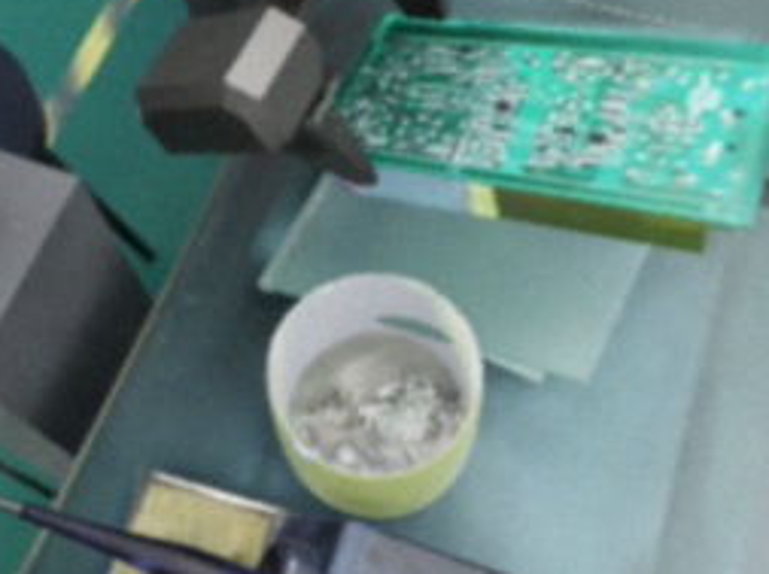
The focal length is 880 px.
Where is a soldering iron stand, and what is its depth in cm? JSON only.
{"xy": [332, 557], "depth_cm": 35.8}
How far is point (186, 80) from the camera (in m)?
0.285
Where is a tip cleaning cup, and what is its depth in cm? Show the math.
Location: (378, 447)
Edge pixels: (373, 274), (373, 516)
Apparent size = 516 − 274 = 242 px
Real size ≈ 11.2 cm
Depth = focal length × real size ÷ apparent size = 880 × 11.2 ÷ 242 = 40.7 cm
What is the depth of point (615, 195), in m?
0.317
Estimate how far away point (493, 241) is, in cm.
44.5
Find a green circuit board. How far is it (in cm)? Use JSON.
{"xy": [655, 141], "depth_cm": 32.4}
